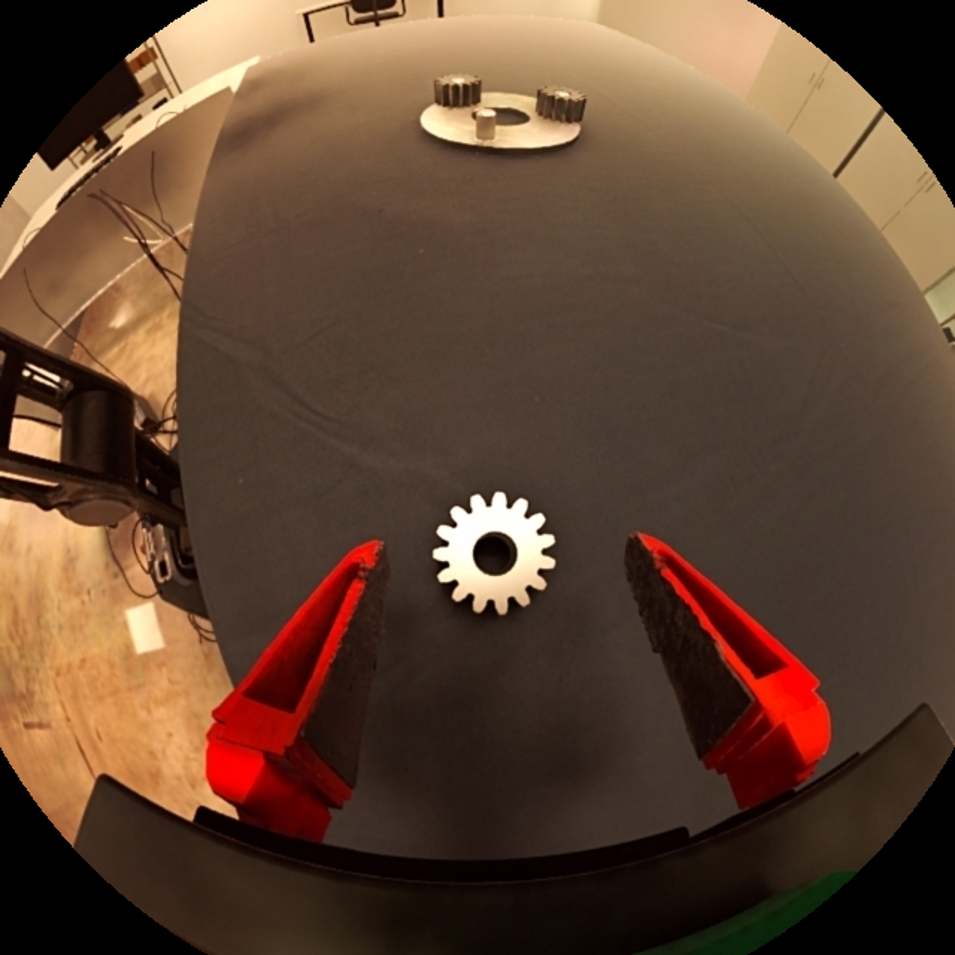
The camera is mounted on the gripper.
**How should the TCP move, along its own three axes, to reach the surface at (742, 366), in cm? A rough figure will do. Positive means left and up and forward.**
-15, +5, +10

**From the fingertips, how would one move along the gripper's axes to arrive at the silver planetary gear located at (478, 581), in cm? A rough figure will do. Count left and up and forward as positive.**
+1, -2, +2

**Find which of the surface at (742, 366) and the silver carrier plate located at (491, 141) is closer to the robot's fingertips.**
surface at (742, 366)

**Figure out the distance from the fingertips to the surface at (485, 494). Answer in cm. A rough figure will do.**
6

